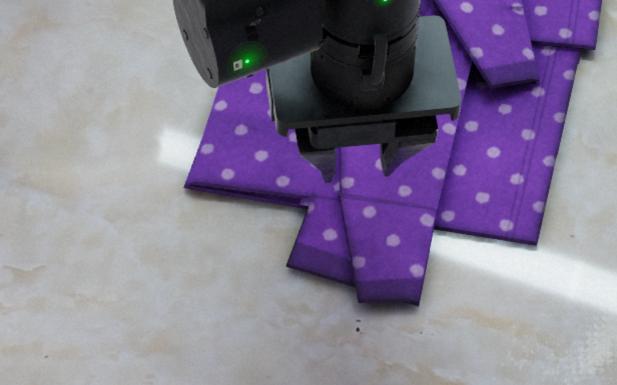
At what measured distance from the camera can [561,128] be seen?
1208 mm

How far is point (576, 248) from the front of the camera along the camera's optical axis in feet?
3.80

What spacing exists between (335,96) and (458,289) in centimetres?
17.4

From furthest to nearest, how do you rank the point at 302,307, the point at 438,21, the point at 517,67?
the point at 517,67
the point at 302,307
the point at 438,21

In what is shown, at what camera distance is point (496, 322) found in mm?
1130

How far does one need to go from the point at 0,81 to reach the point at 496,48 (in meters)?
0.33

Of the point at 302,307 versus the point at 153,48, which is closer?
the point at 302,307

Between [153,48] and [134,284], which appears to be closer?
[134,284]

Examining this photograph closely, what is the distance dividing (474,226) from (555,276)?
0.06 metres

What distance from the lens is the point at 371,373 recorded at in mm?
1115

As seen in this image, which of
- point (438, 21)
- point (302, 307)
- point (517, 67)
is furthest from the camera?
point (517, 67)

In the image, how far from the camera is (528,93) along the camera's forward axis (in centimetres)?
122.7

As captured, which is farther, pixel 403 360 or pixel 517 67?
pixel 517 67

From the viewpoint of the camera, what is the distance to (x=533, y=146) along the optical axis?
120.1 centimetres

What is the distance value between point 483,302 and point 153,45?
302 millimetres

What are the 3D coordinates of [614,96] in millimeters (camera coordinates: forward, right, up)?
(1227, 197, 62)

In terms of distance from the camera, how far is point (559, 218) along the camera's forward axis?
1.17m

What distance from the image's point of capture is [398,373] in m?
1.11

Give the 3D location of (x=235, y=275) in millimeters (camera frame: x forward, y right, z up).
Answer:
(1164, -44, -51)

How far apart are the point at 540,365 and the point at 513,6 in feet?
0.87

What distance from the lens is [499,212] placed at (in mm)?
1172

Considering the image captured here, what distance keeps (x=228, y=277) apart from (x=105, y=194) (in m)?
0.10

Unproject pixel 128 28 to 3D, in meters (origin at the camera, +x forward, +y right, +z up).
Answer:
(1.294, -0.122, 0.112)
